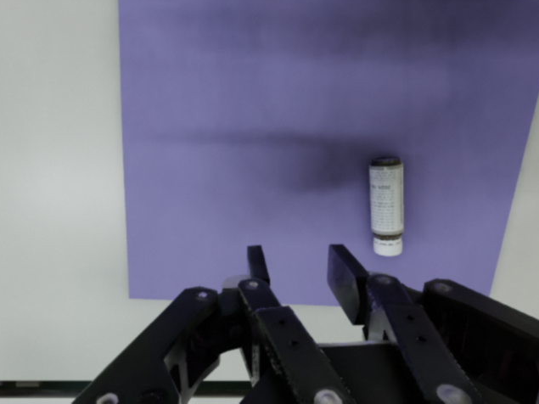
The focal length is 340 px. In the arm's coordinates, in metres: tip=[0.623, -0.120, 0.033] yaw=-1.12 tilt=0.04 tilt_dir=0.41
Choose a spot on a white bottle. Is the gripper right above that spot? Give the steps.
White bottle: pixel (390, 185)
Where the gripper would land: (267, 206)
Error right in the picture ≈ 0.092 m
Error up in the picture ≈ 0.020 m
Picture right, in the arm's axes = (cos(yaw), sin(yaw)) = (cos(-1.12), sin(-1.12)) = (0.436, -0.900)
Picture up, in the arm's axes = (-sin(yaw), cos(yaw)) = (0.900, 0.436)
Move = error right × picture right + error up × picture up = 0.092 × (0.436, -0.900) + 0.020 × (0.900, 0.436) = (0.058, -0.074) m
New position = tip + move = (0.623, -0.120) + (0.058, -0.074) = (0.681, -0.194) m
Length of the move = √(0.058² + (-0.074)²) = 0.094 m
Lined up (within 0.02 m)? 0.094 ≥ 0.02, so no
